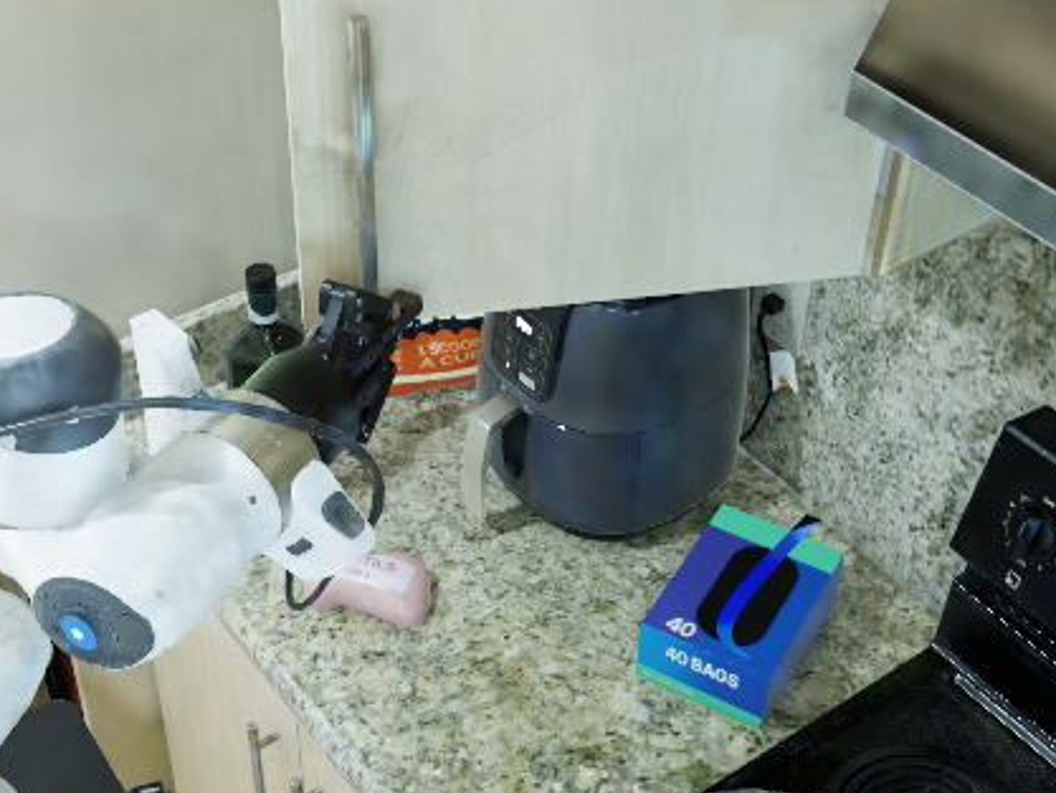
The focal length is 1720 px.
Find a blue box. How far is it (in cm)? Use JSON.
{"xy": [750, 642], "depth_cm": 165.7}
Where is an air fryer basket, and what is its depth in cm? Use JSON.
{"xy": [540, 452], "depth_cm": 179.2}
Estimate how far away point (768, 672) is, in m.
1.629
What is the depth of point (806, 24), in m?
1.105
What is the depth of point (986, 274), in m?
1.552
